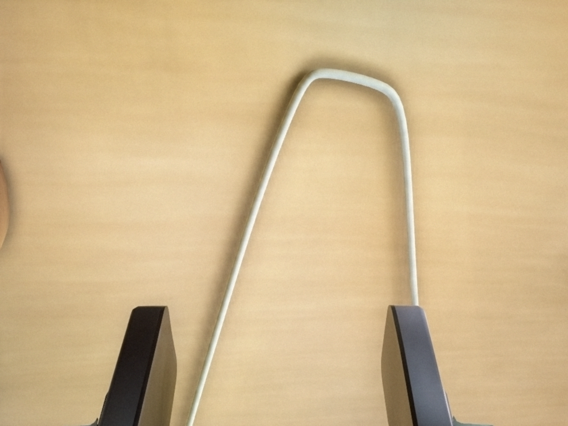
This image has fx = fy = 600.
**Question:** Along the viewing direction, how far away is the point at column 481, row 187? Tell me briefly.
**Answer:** It's 6.6 inches away.

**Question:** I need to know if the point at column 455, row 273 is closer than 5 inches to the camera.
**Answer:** no

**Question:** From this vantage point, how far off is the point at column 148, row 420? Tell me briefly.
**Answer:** About 4.1 inches from the camera.

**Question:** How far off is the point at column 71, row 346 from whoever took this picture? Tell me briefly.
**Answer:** It's roughly 6.9 inches from the lens.

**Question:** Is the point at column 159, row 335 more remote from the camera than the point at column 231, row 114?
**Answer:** no

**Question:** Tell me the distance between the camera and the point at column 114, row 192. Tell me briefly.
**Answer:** 5.9 inches.

